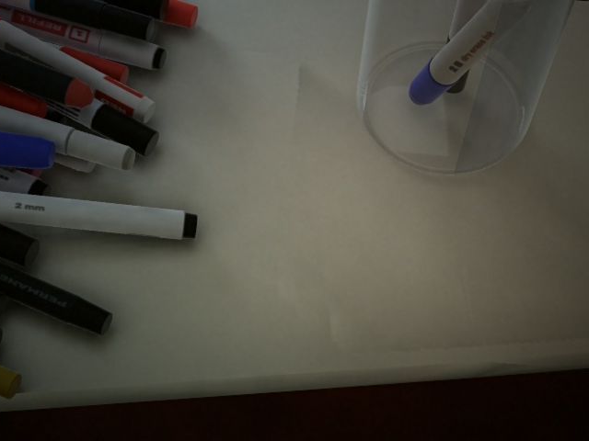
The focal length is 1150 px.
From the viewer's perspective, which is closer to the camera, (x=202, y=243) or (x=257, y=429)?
(x=202, y=243)

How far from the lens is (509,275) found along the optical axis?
60.2cm

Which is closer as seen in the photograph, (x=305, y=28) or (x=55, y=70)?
(x=55, y=70)

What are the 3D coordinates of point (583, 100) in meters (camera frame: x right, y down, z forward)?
(0.166, -0.069, 0.663)

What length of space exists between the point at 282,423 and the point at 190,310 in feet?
3.015

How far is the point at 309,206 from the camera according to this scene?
619 millimetres

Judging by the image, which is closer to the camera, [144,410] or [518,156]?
[518,156]

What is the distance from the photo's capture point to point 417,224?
0.616 meters

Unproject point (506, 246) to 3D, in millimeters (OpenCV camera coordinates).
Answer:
(113, 14, 611)

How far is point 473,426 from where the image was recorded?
1.484 metres

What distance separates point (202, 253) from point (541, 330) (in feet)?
0.588

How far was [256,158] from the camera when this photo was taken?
0.634 metres

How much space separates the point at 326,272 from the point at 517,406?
967 mm

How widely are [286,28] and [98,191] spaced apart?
154mm

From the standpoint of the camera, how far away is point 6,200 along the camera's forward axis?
0.583 meters

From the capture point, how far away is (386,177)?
63.0cm

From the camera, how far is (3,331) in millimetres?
575

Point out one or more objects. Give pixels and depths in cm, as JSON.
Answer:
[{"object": "black capped white marker", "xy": [76, 217], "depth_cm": 58.7}]
